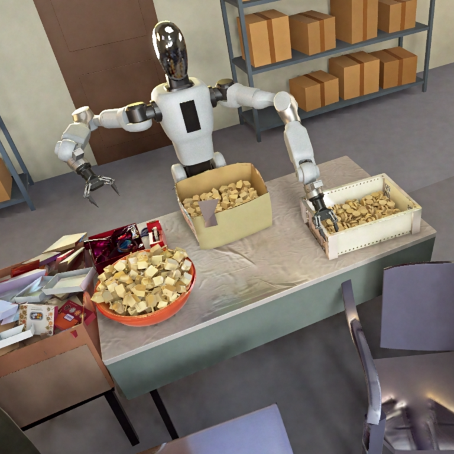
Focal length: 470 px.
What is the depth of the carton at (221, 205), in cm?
219.5
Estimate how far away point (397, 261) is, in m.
2.107
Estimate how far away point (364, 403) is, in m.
2.313
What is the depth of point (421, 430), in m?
1.718
